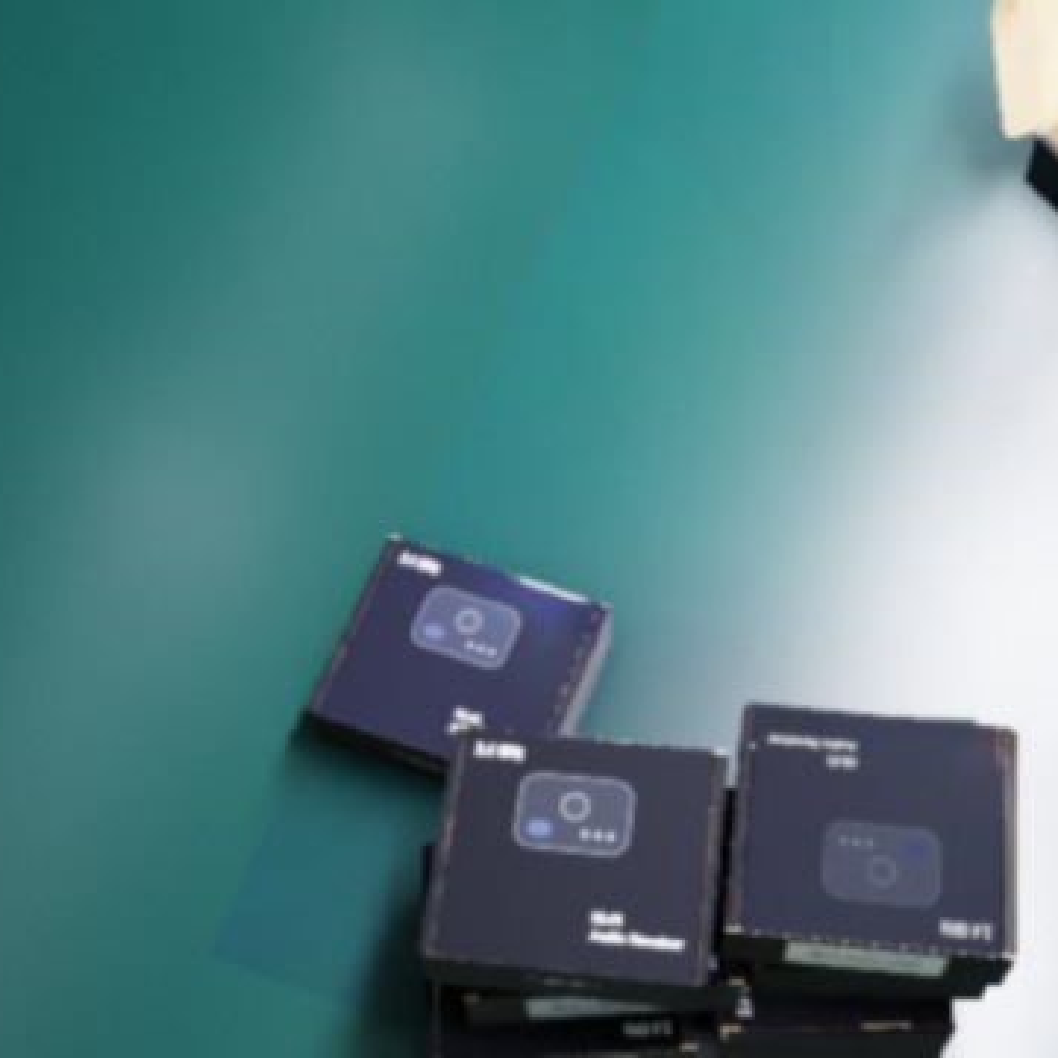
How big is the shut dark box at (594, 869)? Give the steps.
True size ≈ 10.6 cm
Edges: (435, 852), (716, 882)
Size in the image = √((716 - 435)² + (882 - 852)²) = 283 px
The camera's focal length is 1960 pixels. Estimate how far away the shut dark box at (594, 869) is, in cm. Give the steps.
Distance = focal length · true size / size in the image = 1960 · 10.6 / 283 = 73.4 cm
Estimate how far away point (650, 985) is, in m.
0.72
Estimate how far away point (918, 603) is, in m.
0.91
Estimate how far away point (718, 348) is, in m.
0.98
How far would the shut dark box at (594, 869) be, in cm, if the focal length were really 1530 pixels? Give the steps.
Distance = focal length · true size / size in the image = 1530 · 10.6 / 283 = 57.3 cm
